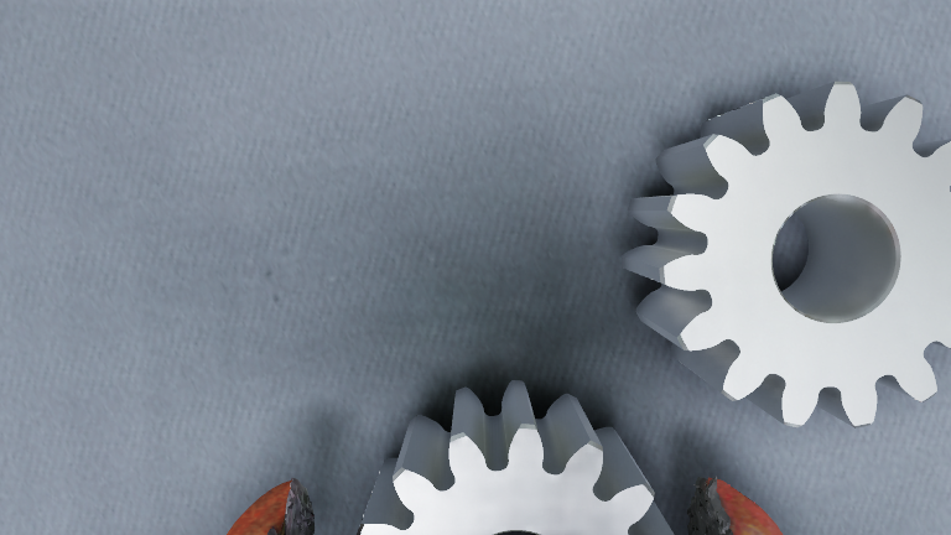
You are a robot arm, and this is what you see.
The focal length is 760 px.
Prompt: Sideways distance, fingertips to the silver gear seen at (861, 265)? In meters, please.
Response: 0.046 m to the right

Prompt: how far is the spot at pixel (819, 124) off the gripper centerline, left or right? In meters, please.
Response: 0.037 m to the right

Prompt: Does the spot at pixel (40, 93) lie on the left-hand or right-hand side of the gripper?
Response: left

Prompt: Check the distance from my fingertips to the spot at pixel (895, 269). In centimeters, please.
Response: about 5.9 cm

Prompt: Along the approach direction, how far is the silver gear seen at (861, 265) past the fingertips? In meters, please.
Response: about 0.016 m

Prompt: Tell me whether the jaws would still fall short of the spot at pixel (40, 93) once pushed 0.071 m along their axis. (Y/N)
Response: N

